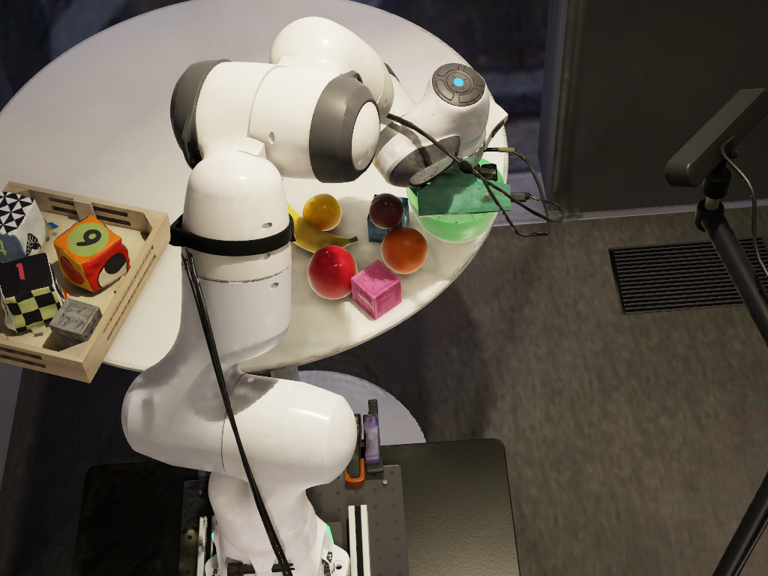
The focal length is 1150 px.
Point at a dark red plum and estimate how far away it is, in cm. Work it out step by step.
Position in the image: (390, 217)
Opposite edges: (386, 192), (386, 228)
Size in the image = 228 − 192 = 36 px
Physical size ≈ 5.4 cm
Distance from the camera = focal length × physical size / size in the image = 1150 × 5.4 / 36 = 172.5 cm
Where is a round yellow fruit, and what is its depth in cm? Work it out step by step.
Position in the image: (329, 217)
Opposite edges: (307, 200), (339, 221)
Size in the image = √((339 − 307)² + (221 − 200)²) = 38 px
Physical size ≈ 6.0 cm
Distance from the camera = focal length × physical size / size in the image = 1150 × 6.0 / 38 = 181.6 cm
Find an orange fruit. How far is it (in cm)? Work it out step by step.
Position in the image: (408, 259)
Opposite edges: (387, 233), (420, 266)
Size in the image = √((420 − 387)² + (266 − 233)²) = 47 px
Physical size ≈ 7.0 cm
Distance from the camera = focal length × physical size / size in the image = 1150 × 7.0 / 47 = 171.3 cm
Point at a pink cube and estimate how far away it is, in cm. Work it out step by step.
Position in the image: (375, 281)
Opposite edges: (363, 270), (390, 309)
Size in the image = √((390 − 363)² + (309 − 270)²) = 47 px
Physical size ≈ 7.3 cm
Distance from the camera = focal length × physical size / size in the image = 1150 × 7.3 / 47 = 178.6 cm
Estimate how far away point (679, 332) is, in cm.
298.4
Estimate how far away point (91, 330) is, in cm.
167.0
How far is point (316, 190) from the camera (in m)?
1.885
